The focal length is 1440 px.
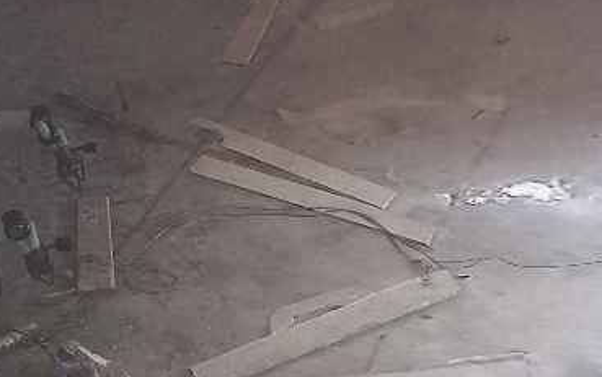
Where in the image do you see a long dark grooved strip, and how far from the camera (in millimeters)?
(123, 123), 4940 millimeters

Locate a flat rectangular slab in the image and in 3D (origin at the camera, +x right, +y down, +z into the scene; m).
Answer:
[93,258], at (-0.629, 0.214, 4.411)

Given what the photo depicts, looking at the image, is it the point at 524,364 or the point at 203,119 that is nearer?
the point at 524,364

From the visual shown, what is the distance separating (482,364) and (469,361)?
38mm

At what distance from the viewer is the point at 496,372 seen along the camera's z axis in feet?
13.142

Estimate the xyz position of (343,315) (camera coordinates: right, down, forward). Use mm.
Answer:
(123, 370, 4182)

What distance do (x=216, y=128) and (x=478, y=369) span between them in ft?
4.541

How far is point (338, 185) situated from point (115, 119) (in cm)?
84.1

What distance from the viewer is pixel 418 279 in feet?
14.045

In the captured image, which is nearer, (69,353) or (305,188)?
(69,353)

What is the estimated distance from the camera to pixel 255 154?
479.1 centimetres

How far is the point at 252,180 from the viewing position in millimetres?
4687

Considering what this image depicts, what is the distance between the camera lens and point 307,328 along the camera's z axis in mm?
4148

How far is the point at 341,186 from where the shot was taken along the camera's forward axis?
183.05 inches

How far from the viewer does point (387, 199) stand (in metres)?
4.594

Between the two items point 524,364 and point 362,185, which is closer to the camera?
point 524,364

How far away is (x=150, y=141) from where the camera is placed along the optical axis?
486.5 cm

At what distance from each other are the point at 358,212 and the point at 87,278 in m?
0.864

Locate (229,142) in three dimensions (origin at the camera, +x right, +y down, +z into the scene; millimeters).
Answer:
(-240, -153, 4841)
